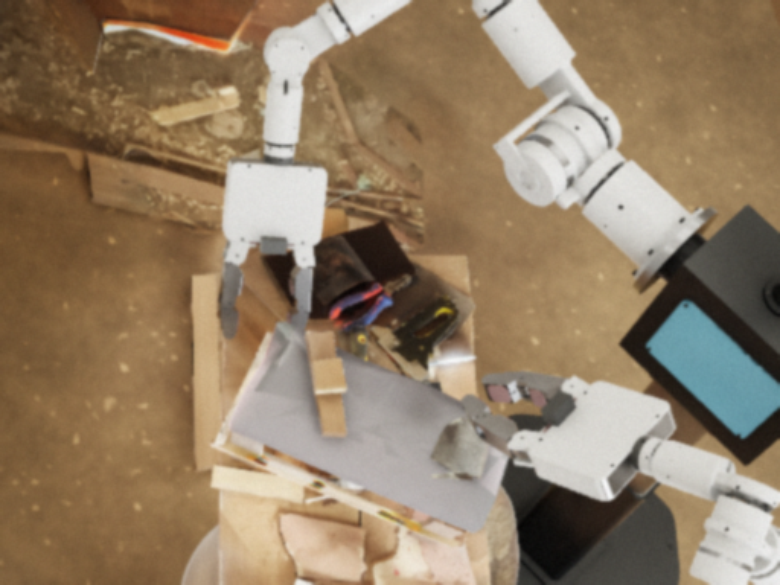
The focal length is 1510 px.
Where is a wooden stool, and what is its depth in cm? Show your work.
Location: (405, 442)
Edge pixels: (242, 382), (497, 494)
Size in the image = sqrt((497 - 242)^2 + (494 - 382)^2) = 279 px
True size ≈ 40.5 cm
Depth = focal length * true size / size in the image = 1510 * 40.5 / 279 = 219.2 cm
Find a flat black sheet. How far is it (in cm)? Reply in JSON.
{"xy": [370, 241], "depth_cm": 267.1}
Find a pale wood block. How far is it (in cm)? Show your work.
Location: (226, 476)
Edge pixels: (211, 475), (302, 492)
Size in the image = sqrt((302 - 211)^2 + (492 - 475)^2) = 93 px
True size ≈ 14.8 cm
Depth = focal length * true size / size in the image = 1510 * 14.8 / 93 = 240.3 cm
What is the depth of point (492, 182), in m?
3.939
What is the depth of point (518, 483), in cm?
328.4
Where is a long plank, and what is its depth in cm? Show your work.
Location: (203, 207)
Edge pixels: (149, 214), (159, 169)
Size in the image = sqrt((159 - 149)^2 + (214 - 169)^2) = 46 px
True size ≈ 11.8 cm
Depth = focal length * true size / size in the image = 1510 * 11.8 / 46 = 387.3 cm
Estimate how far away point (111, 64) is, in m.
3.857
